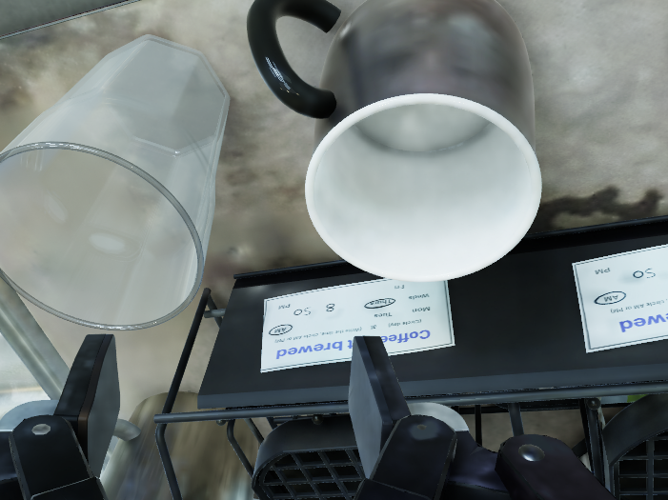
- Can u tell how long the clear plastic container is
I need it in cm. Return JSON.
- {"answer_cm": 13.0}
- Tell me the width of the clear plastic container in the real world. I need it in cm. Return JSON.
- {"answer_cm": 8.5}
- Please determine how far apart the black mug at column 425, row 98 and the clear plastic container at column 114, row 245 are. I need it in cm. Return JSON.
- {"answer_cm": 16.4}
